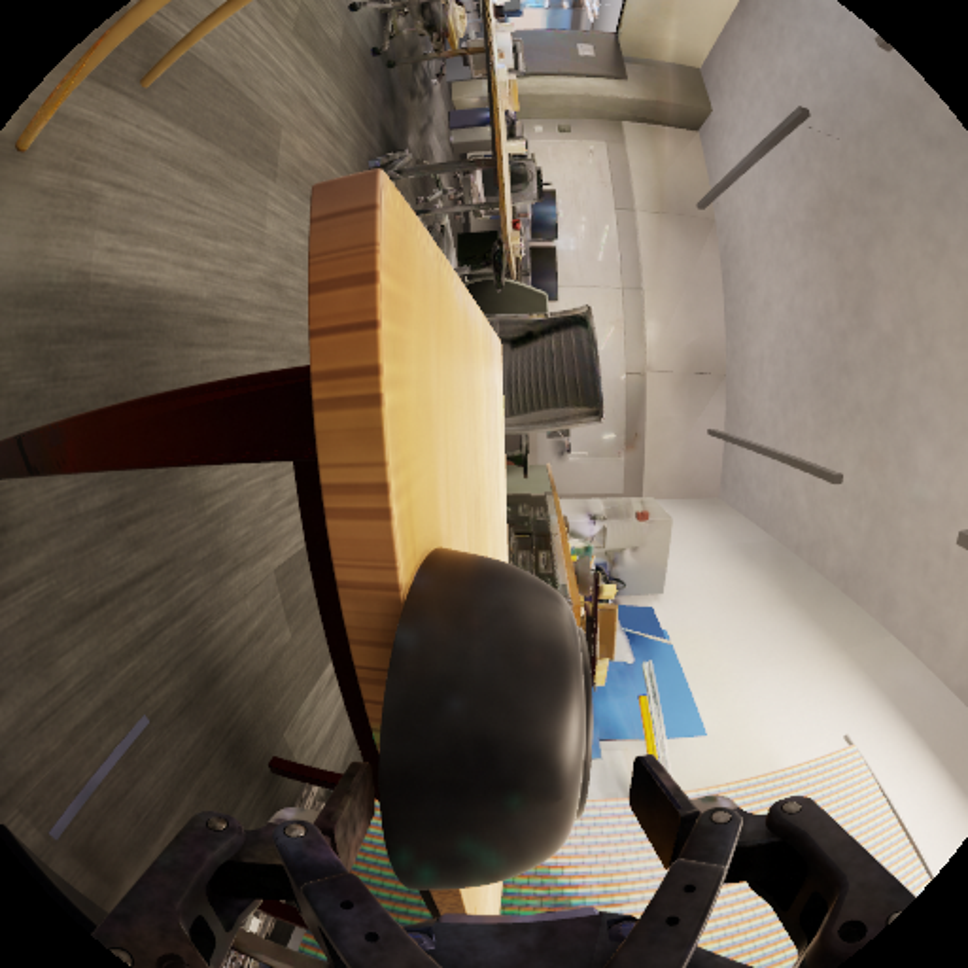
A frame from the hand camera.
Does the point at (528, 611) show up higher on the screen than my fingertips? yes
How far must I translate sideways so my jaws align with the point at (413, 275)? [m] left: 0.035 meters
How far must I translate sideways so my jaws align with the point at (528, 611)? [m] right: 0.009 meters
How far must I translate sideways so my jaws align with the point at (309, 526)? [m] left: 0.097 meters
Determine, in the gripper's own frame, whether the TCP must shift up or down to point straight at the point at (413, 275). up
